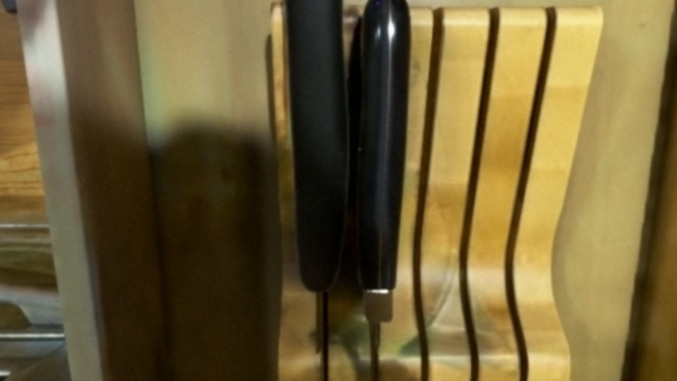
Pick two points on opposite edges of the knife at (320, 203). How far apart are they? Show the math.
Physical size ≈ 2.1 cm
Opposite edges: (294, 205), (346, 203)
Apparent size = √((346 − 294)² + (205 − 203)²) = 52 px
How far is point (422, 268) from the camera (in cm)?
25.4
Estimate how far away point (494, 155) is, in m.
0.23
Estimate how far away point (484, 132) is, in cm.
22.4
